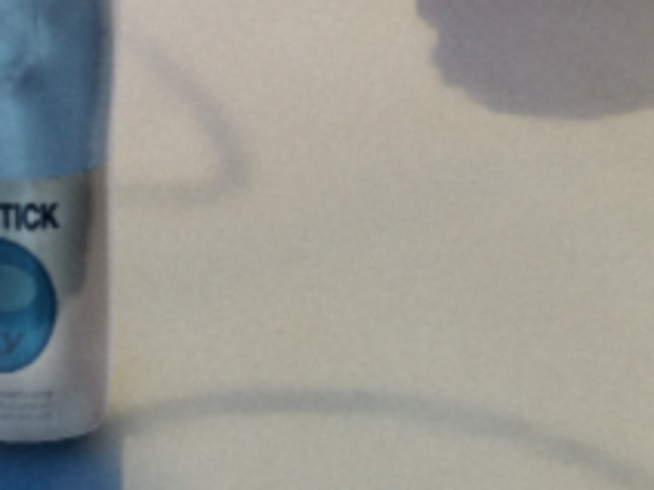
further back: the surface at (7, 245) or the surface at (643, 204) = The surface at (643, 204).
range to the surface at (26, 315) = 17.9 inches.
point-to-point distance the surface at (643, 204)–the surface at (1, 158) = 7.7 inches.
